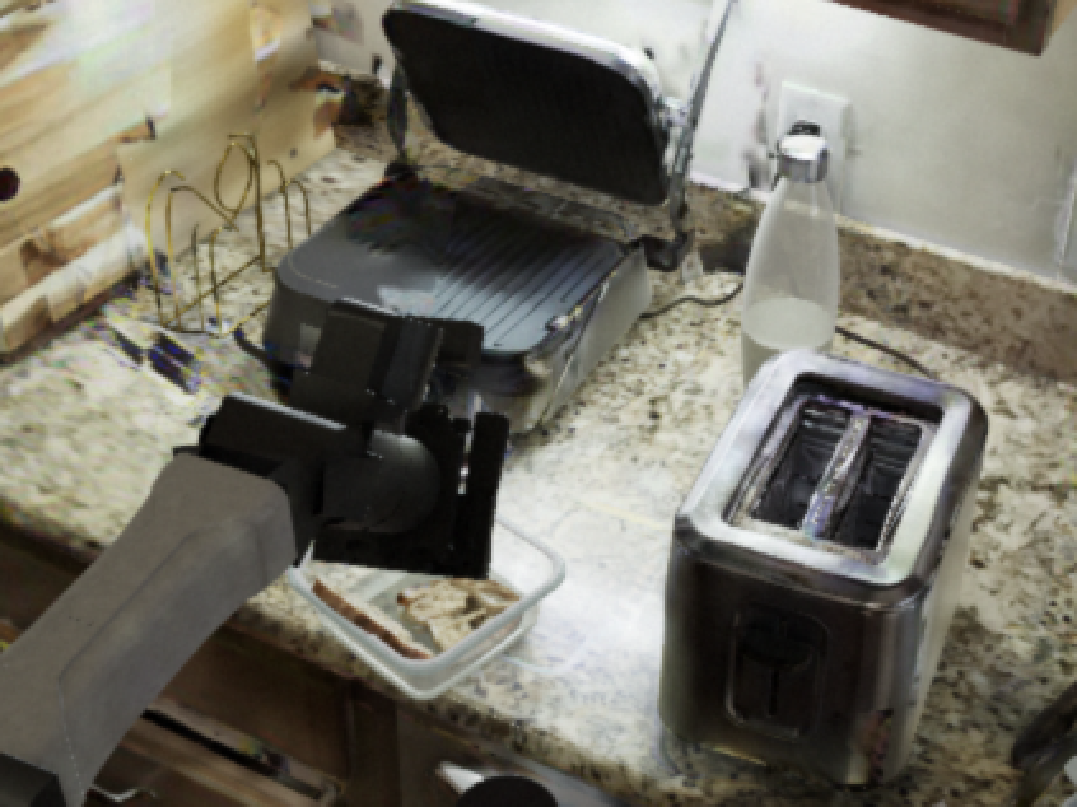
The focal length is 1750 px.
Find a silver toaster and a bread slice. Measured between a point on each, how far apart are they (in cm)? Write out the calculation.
Silver toaster: at (831, 647), depth ≈ 117.8 cm
Bread slice: at (378, 624), depth ≈ 127.6 cm
Offset across the image ≈ 32.6 cm
Depth offset = 127.6 − 117.8 = 9.8 cm
Straight-line distance = √(offset across the image² + depth offset²) = √(32.6² + 9.8²) = 34.0 cm
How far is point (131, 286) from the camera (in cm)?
172.5
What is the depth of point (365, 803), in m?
1.501
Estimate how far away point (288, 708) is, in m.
1.453
